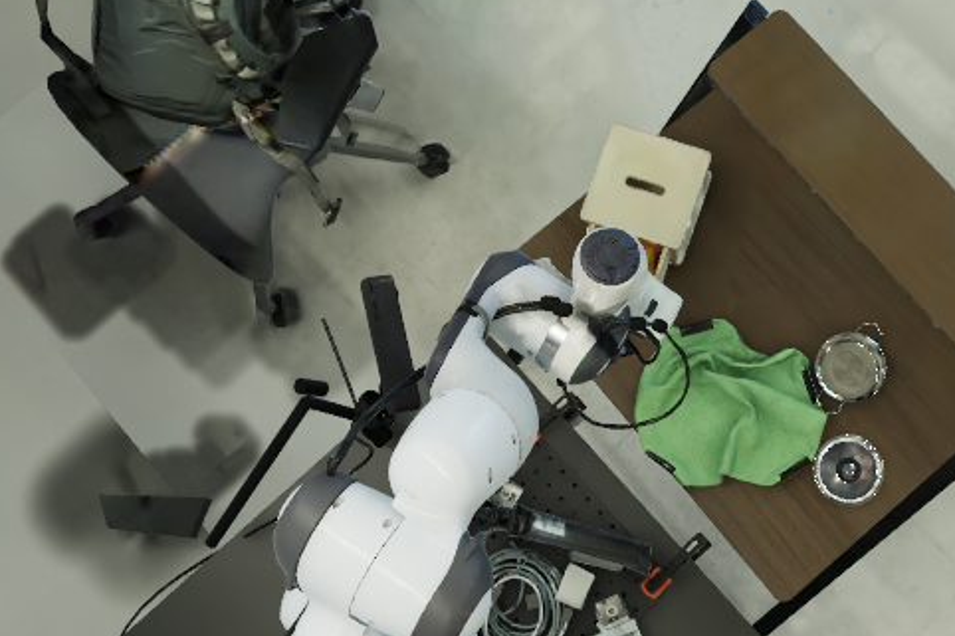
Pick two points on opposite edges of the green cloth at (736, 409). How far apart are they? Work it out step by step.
Actual size ≈ 19.5 cm
Edges: (714, 485), (754, 352)
Size in pixels = √((754 − 714)² + (485 − 352)²) = 139 px
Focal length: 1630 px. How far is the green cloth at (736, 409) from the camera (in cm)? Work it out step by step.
Depth = focal length × actual size ÷ size in pixels = 1630 × 19.5 ÷ 139 = 228.7 cm
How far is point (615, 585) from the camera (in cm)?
221.0
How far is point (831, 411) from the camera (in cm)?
231.1
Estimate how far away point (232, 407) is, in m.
3.06
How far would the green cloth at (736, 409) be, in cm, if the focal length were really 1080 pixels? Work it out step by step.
Depth = focal length × actual size ÷ size in pixels = 1080 × 19.5 ÷ 139 = 151.5 cm
